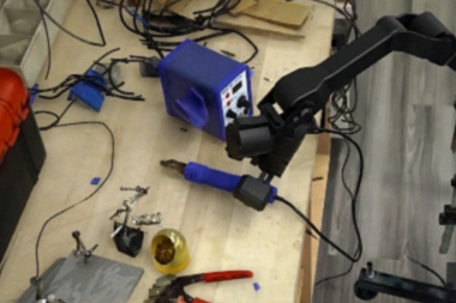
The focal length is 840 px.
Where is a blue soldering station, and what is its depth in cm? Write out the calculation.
Pixel: (217, 92)
Endpoints: (158, 65), (253, 111)
Apparent span = √((253 − 158)² + (111 − 65)²) = 106 px
Real span ≈ 21.0 cm
Distance = focal length × real span ÷ apparent span = 840 × 21.0 ÷ 106 = 166.4 cm
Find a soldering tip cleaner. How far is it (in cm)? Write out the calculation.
Pixel: (175, 247)
Endpoints: (171, 228), (171, 273)
Apparent span = 273 − 228 = 45 px
Real span ≈ 8.2 cm
Distance = focal length × real span ÷ apparent span = 840 × 8.2 ÷ 45 = 153.1 cm
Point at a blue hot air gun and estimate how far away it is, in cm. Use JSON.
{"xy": [189, 170], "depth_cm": 159.3}
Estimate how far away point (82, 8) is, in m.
1.978
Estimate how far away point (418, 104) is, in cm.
309.2
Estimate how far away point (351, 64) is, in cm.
133.1
